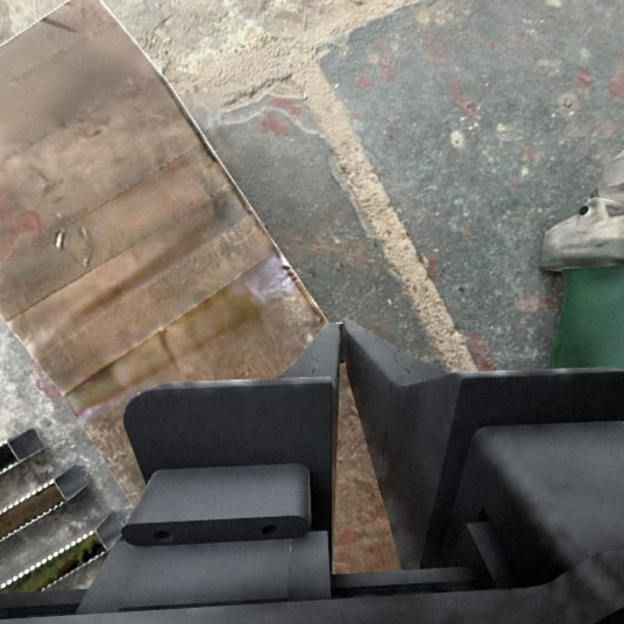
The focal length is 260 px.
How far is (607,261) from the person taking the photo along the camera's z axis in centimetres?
17.6

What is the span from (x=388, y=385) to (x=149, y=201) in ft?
0.491

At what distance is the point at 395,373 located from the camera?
0.202 ft

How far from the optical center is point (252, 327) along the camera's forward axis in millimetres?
141

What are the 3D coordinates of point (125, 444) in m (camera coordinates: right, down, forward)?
(-0.098, 0.070, 0.144)

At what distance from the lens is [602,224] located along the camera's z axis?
0.178 meters

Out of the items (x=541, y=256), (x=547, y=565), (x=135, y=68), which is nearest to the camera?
(x=547, y=565)

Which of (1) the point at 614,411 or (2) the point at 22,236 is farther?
(2) the point at 22,236

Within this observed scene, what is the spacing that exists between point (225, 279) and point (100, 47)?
0.452ft

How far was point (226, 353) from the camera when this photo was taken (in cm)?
14.2

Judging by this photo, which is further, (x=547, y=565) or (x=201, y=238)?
(x=201, y=238)

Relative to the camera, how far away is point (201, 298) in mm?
140

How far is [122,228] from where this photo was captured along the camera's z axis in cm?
13.9

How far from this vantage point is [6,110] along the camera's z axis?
0.135m

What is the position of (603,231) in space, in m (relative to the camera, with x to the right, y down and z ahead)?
(0.212, -0.059, 0.178)

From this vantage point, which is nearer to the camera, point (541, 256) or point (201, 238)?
point (201, 238)

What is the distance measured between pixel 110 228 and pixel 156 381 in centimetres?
8.4

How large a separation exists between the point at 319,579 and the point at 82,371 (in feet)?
0.535

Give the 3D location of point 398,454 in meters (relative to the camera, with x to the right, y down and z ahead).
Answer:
(0.019, 0.031, 0.058)

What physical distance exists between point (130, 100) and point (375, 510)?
256mm

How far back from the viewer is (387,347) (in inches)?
3.05

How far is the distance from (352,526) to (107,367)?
0.157 meters

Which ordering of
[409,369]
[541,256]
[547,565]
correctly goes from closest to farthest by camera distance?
[547,565] < [409,369] < [541,256]
